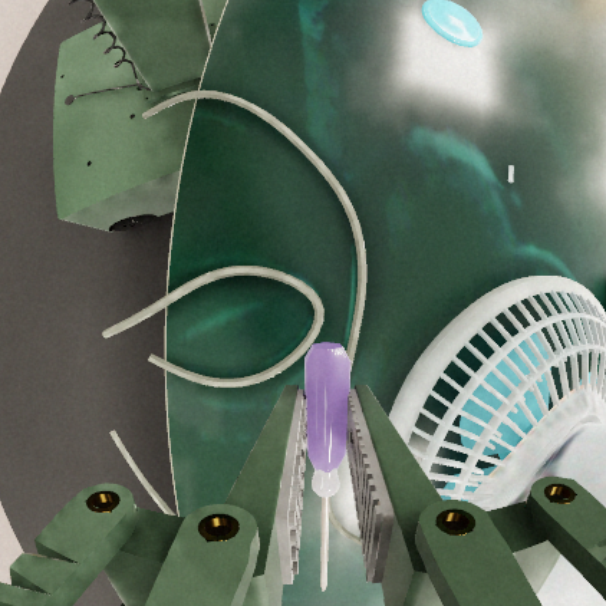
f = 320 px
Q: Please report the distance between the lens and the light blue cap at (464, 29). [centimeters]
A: 15.3
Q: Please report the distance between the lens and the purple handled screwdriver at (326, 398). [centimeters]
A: 10.1
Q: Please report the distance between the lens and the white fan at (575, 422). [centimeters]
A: 11.4
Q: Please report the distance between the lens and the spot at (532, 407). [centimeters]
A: 15.7
